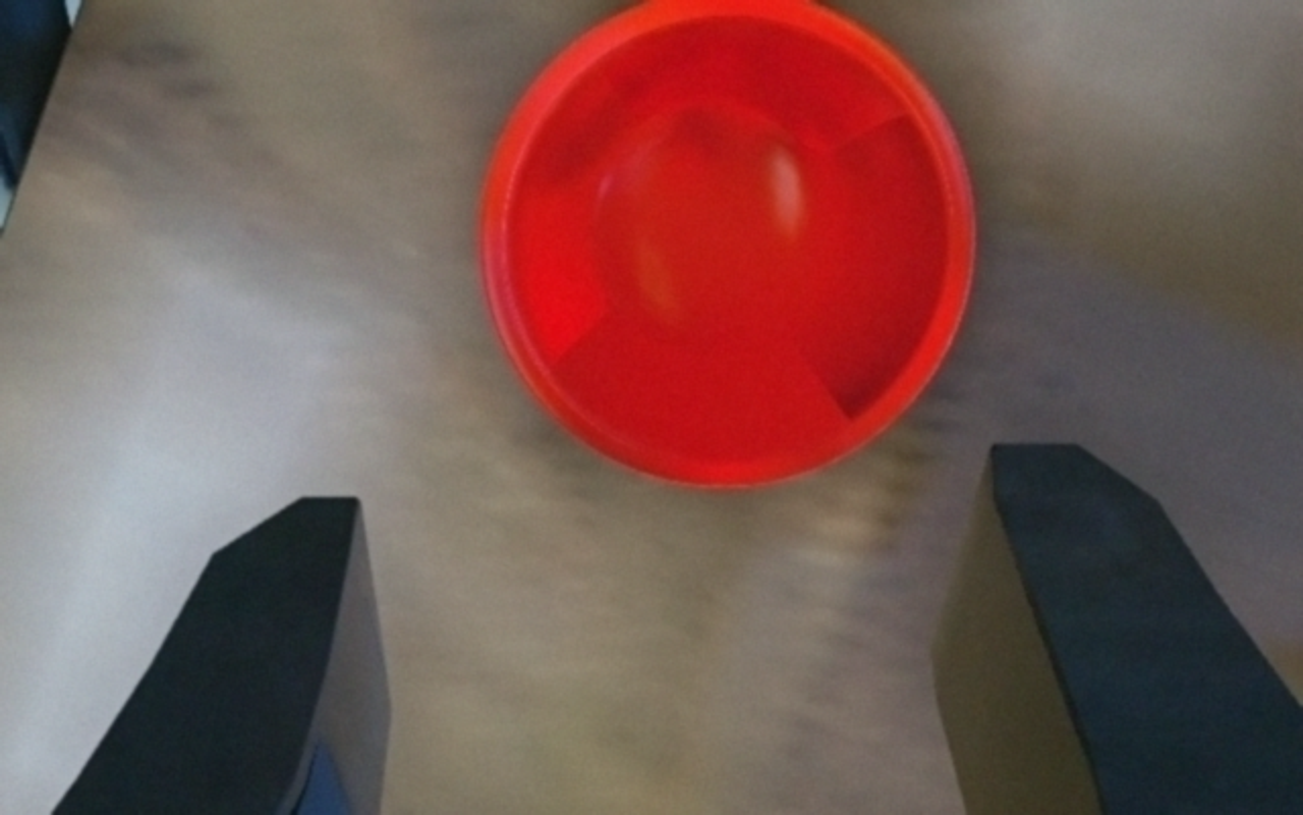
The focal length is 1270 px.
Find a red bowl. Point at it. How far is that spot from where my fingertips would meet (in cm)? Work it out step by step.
Where the fingertips would meet: at (671, 562), depth ≈ 11.0 cm
Red bowl: at (792, 306), depth ≈ 14.4 cm
Ahead = object depth − fingertip depth = 14.4 − 11.0 = 3.4 cm
Right of the fingertips ≈ 1.4 cm
Down from the fingertips ≈ -2.5 cm
Straight-line distance = √(ahead² + right² + down²) = √(3.4² + 1.4² + (-2.5)²) = 4.4 cm
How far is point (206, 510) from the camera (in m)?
0.154
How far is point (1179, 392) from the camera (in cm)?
15.2
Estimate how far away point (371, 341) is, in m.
0.150
